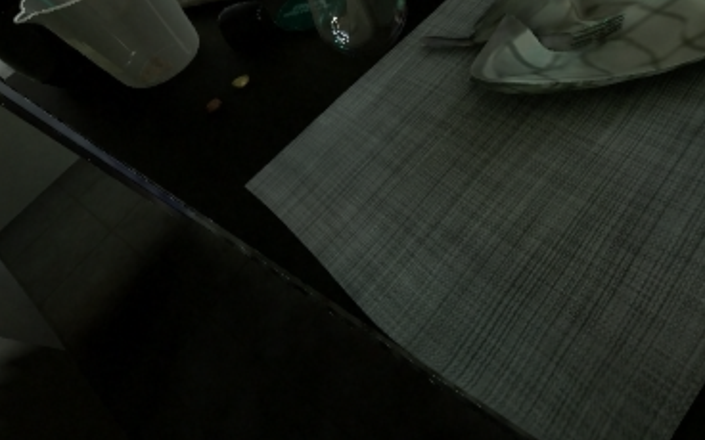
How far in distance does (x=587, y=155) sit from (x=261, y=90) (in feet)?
1.05

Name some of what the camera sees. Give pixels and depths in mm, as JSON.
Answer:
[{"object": "dark rounded block", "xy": [251, 23], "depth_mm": 428}, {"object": "clear plastic jug", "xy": [129, 4], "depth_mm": 401}]

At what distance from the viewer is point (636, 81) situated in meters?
0.27

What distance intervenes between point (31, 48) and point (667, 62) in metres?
0.65

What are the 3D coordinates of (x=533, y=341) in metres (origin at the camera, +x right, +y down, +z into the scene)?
(0.102, 0.067, 0.221)

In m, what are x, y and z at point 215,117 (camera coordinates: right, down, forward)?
(-0.141, -0.111, 0.424)

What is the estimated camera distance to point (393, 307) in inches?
10.24

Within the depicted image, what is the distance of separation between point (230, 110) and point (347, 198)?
0.627ft

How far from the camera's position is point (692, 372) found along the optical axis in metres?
0.19

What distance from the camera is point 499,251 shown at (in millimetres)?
250

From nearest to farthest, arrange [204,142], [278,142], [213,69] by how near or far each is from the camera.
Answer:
1. [278,142]
2. [204,142]
3. [213,69]

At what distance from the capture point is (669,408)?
0.19m

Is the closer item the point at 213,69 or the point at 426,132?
the point at 426,132

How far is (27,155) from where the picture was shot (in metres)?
1.77

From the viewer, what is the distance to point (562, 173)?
0.26 metres

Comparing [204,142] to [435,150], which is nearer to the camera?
[435,150]

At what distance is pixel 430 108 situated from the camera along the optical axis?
32.6 centimetres

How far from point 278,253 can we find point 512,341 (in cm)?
17.7
